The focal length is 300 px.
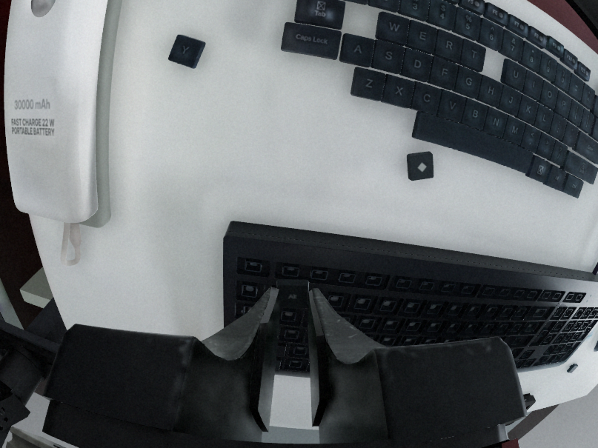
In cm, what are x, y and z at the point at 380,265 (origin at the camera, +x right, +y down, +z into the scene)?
(5.0, 2.5, 17.9)

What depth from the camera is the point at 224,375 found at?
46 mm

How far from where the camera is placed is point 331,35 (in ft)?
0.433

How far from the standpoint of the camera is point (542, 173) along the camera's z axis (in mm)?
160

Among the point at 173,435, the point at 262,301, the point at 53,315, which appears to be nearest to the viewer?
the point at 173,435

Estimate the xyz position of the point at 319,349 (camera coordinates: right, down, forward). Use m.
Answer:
(0.006, 0.036, 0.082)

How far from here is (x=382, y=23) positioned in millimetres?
128

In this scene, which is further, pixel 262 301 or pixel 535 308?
pixel 535 308

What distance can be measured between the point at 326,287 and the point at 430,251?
0.244ft

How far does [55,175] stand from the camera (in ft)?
0.425

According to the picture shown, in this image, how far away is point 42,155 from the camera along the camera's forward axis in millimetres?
124

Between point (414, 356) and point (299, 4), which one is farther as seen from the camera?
point (299, 4)

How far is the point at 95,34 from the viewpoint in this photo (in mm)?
109

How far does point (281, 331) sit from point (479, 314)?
16.0 centimetres

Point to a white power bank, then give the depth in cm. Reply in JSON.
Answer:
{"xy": [46, 152], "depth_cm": 12.3}

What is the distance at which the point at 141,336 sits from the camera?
32mm

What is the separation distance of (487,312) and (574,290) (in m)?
0.105

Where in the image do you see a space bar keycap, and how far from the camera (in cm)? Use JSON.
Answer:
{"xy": [513, 153], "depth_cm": 15.6}

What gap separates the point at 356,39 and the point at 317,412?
0.164 metres
